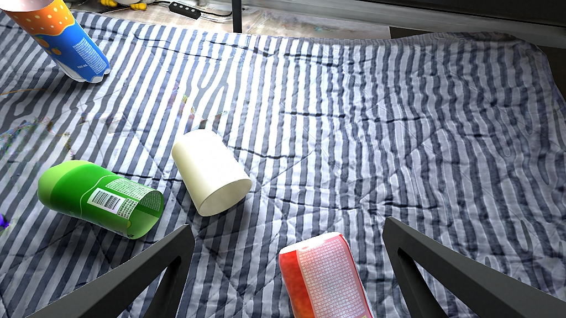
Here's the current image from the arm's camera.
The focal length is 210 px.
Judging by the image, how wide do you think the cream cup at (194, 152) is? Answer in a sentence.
That'd be about 7 centimeters.

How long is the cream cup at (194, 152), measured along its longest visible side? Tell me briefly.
Somewhere around 11 centimeters.

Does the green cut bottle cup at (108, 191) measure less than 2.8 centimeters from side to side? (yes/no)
No.

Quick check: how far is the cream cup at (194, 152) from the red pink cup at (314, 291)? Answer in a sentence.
It comes to 20 centimeters.

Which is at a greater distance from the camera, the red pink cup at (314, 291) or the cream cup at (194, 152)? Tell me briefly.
The cream cup.

